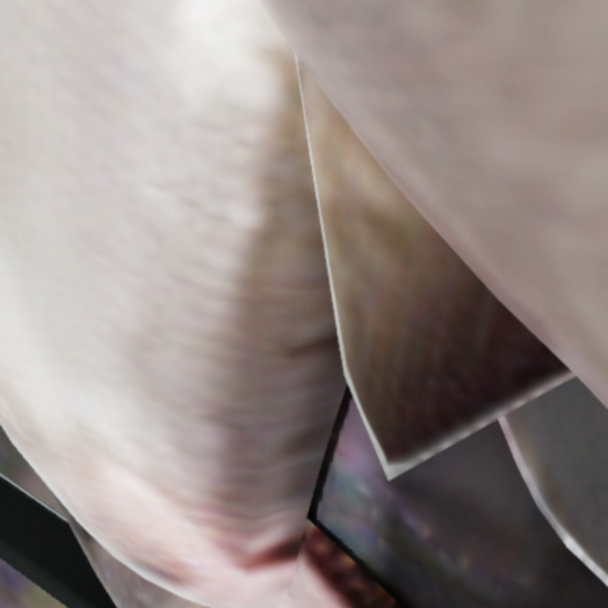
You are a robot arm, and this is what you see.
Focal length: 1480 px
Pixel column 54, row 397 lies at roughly 17.4 centimetres from the camera.
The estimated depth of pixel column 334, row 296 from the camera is 13.4 centimetres.
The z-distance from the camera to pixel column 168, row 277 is 15.1 centimetres.
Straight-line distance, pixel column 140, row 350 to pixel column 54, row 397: 1.9 centimetres.
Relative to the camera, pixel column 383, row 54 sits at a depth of 8.0 centimetres.
